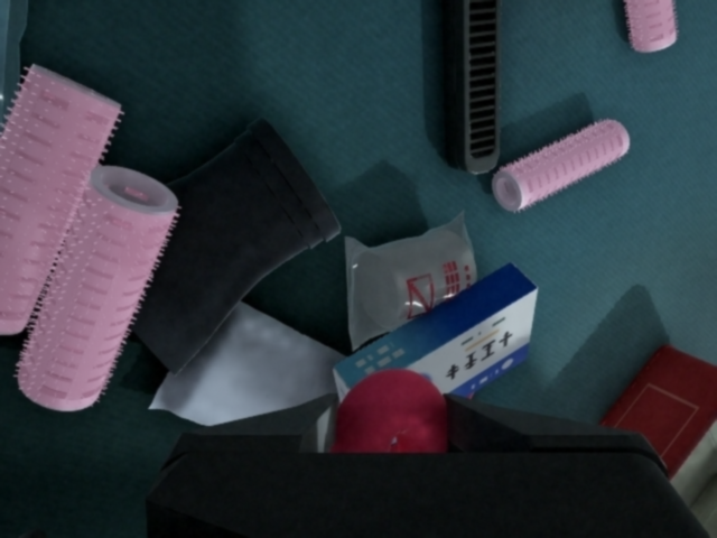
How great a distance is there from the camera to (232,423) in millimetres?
117

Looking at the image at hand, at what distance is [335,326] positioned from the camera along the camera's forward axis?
319 millimetres

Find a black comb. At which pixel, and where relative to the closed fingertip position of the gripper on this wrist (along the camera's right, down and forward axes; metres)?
(482, 150), offset (0.047, -0.091, 0.137)

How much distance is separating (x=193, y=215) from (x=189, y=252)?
1.4 cm

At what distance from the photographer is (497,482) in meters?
0.094

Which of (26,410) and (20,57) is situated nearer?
(20,57)

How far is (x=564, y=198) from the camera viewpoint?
37.8 cm

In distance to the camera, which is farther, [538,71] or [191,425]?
[538,71]

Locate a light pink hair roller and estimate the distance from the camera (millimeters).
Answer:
[512, 179], 330 millimeters

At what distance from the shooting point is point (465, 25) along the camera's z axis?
29.1 cm

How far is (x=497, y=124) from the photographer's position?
0.316 metres

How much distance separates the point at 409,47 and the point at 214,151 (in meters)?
0.096

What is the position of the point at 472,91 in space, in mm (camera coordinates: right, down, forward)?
(49, -76, 303)

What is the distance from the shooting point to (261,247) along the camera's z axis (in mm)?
241

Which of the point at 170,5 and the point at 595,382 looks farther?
the point at 595,382

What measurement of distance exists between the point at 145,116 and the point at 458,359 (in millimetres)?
160

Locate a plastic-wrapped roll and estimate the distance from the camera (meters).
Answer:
[385,276], 0.287 meters

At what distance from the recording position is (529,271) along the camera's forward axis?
14.95 inches

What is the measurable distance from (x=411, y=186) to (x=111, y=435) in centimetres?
16.3

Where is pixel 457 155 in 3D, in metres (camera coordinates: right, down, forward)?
(0.044, -0.051, 0.315)
